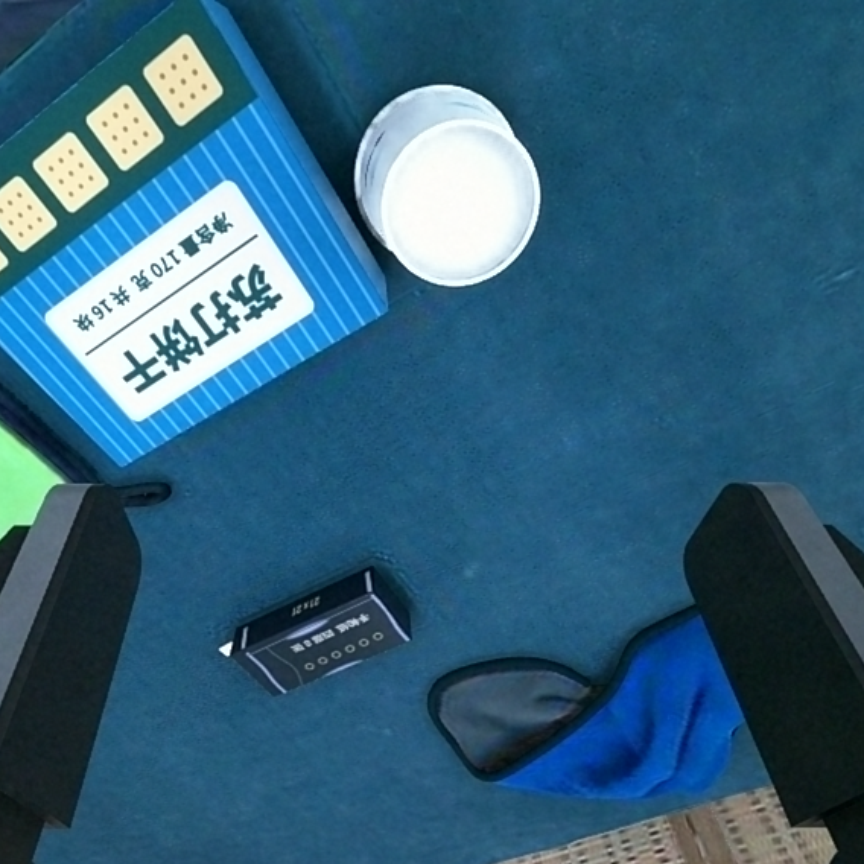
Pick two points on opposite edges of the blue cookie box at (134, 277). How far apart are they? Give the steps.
Actual span ≈ 16.2 cm
Endpoints: (24, 370), (302, 138)
Apparent span = √((302 − 24)² + (370 − 138)²) = 362 px
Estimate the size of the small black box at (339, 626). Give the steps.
Actual span ≈ 11.8 cm
Endpoints: (245, 670), (399, 599)
Apparent span = √((399 − 245)² + (670 − 599)²) = 170 px
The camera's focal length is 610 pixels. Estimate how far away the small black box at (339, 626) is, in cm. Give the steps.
Distance from the camera = focal length × actual span / apparent span = 610 × 11.8 / 170 = 42.3 cm
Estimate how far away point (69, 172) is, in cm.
24.2
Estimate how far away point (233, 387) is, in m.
0.286
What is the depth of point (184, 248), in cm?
25.6
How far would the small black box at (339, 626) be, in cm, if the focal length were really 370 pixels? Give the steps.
Distance from the camera = focal length × actual span / apparent span = 370 × 11.8 / 170 = 25.7 cm
